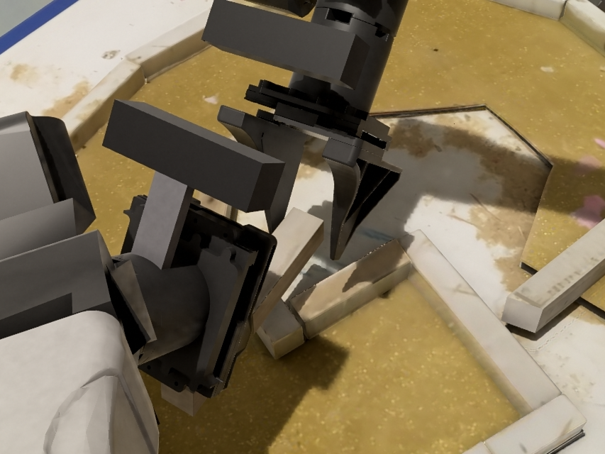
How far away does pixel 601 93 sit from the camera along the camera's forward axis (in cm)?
74.0

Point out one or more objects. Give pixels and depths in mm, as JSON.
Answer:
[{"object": "long whitish-grey bar", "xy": [529, 309], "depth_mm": 544}]

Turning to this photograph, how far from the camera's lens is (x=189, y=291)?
1.234 ft

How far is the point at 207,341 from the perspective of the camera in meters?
0.40

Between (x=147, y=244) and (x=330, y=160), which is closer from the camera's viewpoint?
(x=147, y=244)

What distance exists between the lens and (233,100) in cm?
74.9

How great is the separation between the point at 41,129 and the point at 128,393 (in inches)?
6.09

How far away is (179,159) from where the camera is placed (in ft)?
1.17

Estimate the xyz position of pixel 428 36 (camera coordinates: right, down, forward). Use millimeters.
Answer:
(137, -209, 806)

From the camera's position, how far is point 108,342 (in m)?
0.21

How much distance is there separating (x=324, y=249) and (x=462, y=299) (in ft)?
0.43

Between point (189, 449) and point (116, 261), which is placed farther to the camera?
point (189, 449)

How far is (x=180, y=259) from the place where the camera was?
388 millimetres

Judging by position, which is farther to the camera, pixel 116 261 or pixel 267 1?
pixel 267 1

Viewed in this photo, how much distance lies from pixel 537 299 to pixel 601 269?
68 mm

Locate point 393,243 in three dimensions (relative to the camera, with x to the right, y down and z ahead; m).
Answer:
(0.074, 0.014, 0.597)

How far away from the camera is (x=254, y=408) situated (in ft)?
1.80

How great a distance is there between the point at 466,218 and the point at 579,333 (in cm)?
13.9
